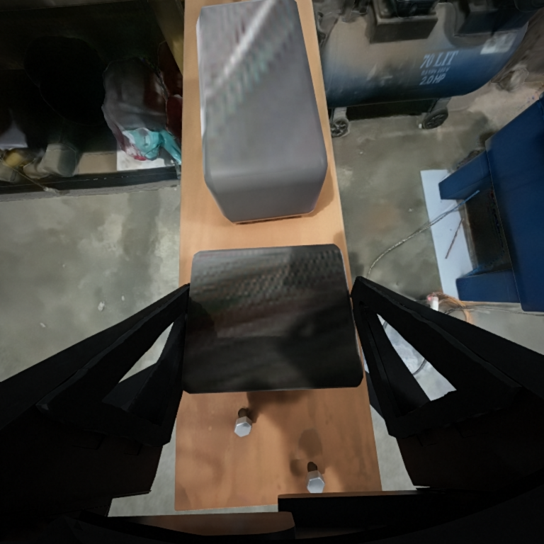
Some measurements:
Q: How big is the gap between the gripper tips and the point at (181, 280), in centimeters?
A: 7.9 centimeters
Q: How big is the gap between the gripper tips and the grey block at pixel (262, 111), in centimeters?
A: 9.9 centimeters
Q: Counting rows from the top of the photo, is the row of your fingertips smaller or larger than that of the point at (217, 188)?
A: larger
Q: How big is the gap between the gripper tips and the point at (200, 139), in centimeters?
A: 15.2 centimeters
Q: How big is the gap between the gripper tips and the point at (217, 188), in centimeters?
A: 6.4 centimeters
